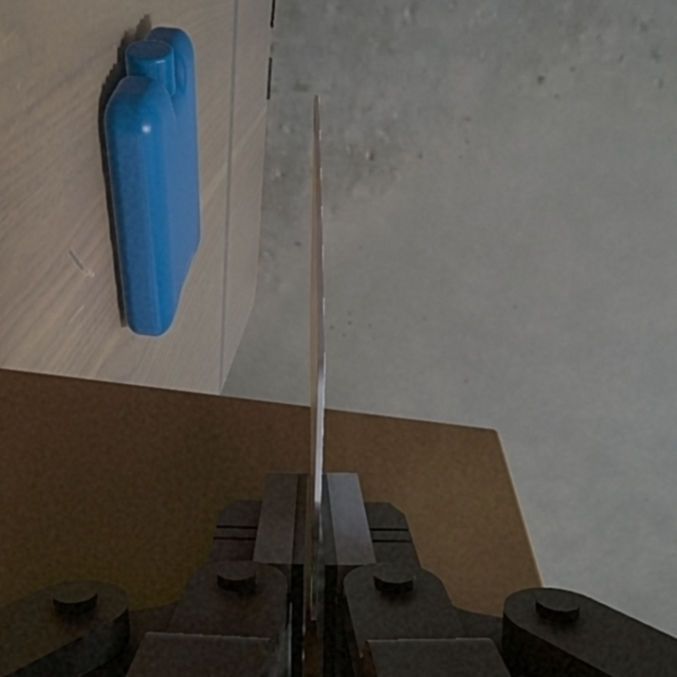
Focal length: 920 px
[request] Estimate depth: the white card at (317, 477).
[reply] The white card at (317, 477) sits about 12.7 cm away.
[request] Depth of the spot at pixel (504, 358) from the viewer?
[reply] Somewhere near 105.8 cm.
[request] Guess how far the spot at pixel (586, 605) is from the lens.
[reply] About 10.9 cm.
